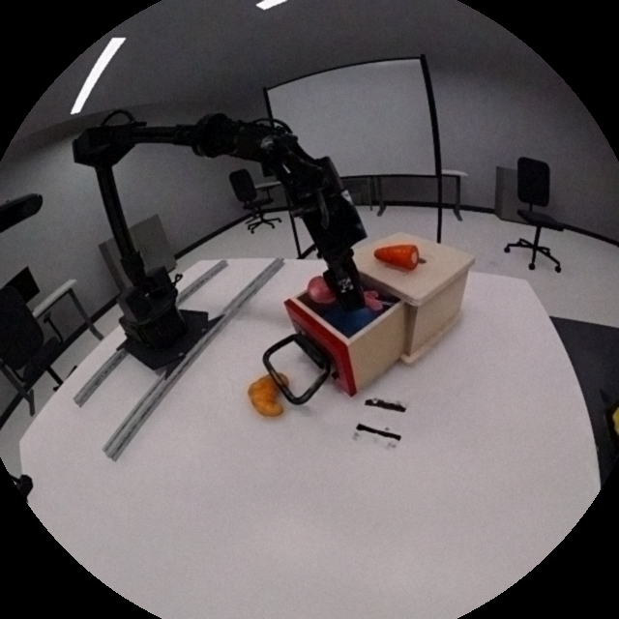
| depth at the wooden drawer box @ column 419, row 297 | 22 centimetres. |
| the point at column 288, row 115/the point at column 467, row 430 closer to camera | The point at column 467, row 430. |
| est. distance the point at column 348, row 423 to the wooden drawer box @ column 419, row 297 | 16 centimetres. |
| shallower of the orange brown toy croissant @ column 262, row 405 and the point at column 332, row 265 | The point at column 332, row 265. |
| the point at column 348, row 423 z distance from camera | 24 centimetres. |
